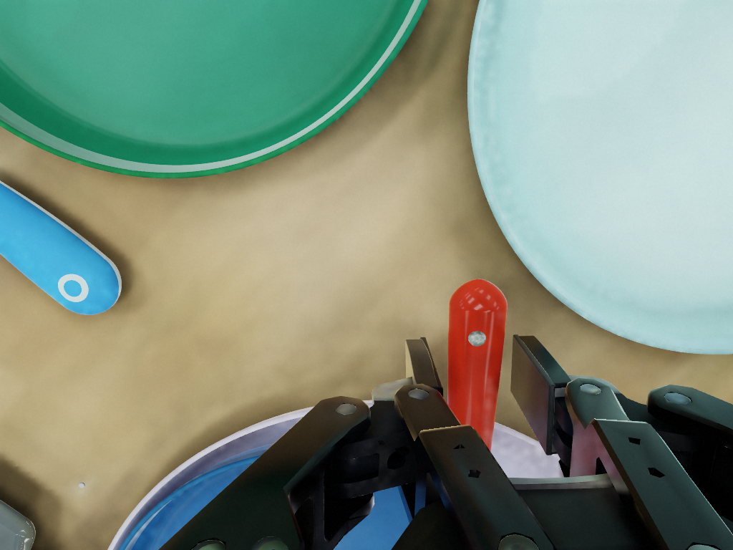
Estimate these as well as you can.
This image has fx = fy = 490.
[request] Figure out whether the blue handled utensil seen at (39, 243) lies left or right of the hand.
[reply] left
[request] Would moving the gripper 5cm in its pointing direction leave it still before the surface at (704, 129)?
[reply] no
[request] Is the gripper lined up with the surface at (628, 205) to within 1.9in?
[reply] no
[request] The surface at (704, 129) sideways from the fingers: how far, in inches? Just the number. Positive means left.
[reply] -3
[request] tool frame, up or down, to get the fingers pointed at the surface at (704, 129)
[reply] up
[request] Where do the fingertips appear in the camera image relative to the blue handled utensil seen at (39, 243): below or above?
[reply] below
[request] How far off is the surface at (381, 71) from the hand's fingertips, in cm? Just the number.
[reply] 10
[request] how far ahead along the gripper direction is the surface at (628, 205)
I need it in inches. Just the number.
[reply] 1
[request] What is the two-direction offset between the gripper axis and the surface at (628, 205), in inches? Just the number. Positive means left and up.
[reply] (-2, 2)
